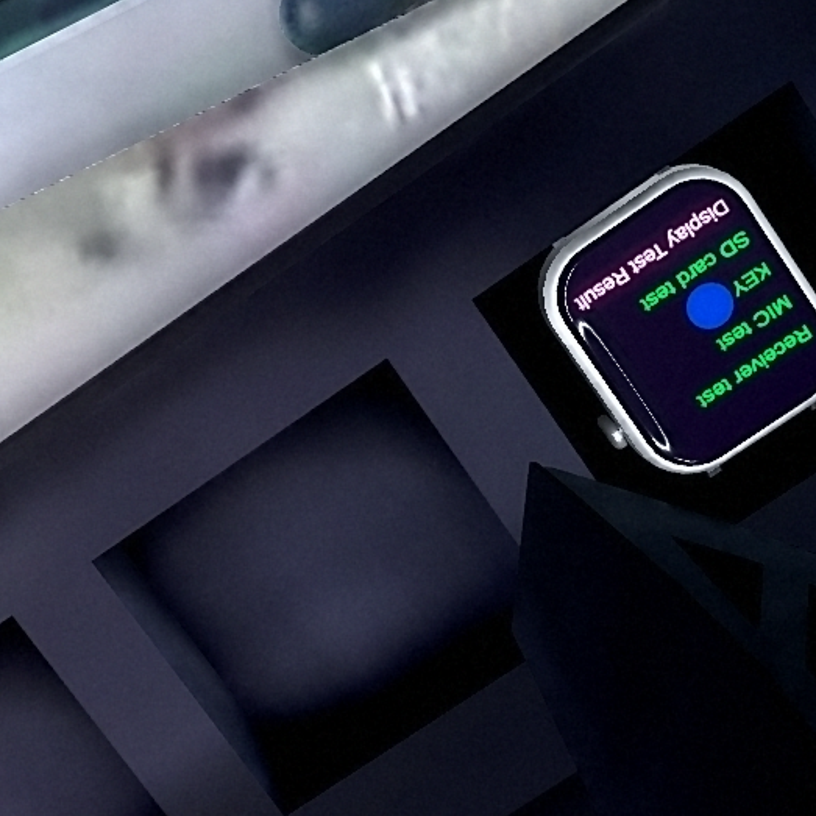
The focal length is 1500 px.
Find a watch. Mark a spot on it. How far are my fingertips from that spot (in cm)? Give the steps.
Where the fingertips would meet: at (239, 540), depth ≈ 12.4 cm
Watch: at (706, 314), depth ≈ 23.6 cm
Ahead = object depth − fingertip depth = 23.6 − 12.4 = 11.2 cm
Right of the fingertips ≈ 7.7 cm
Down from the fingertips ≈ -2.2 cm
Distance = √(ahead² + right² + down²) = √(11.2² + 7.7² + (-2.2)²) = 13.8 cm
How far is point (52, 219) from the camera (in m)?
0.257
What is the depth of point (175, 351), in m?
0.228
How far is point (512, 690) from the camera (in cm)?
23.8
